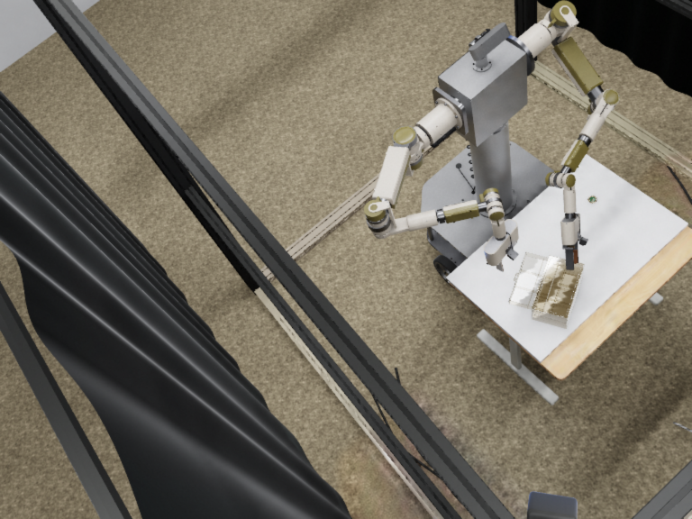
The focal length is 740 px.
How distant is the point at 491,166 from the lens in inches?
116.74

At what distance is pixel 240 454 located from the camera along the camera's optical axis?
63.86 inches

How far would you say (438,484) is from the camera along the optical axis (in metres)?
3.141

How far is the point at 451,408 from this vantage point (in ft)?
10.774

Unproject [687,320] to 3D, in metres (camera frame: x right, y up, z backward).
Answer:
(1.497, -0.266, -3.239)

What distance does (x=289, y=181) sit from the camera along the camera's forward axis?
13.439 ft

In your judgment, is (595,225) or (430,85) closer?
(595,225)

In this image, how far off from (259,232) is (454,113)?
148.0 cm

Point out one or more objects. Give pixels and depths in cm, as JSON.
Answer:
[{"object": "clear brown box", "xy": [535, 276], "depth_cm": 279.1}]

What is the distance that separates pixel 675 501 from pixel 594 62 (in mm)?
3500

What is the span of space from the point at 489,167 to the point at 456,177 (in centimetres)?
46.0

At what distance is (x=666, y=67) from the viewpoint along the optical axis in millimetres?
3772

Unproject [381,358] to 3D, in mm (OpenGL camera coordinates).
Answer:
(167, -463, -3473)

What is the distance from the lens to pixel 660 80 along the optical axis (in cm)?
387.0

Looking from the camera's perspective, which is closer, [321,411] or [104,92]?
[104,92]

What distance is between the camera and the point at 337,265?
3.769 meters

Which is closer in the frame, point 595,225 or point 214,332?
point 595,225

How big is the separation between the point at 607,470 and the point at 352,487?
106.5 cm
